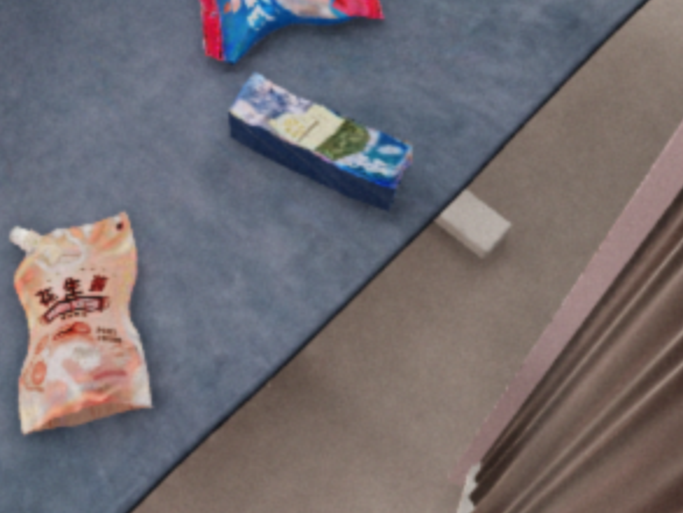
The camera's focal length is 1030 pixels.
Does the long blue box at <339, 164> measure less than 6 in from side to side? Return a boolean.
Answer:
True
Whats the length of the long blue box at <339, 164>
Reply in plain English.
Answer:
Looks like 7 in.
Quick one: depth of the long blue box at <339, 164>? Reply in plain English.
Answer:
Roughly 36 in from the viewpoint.
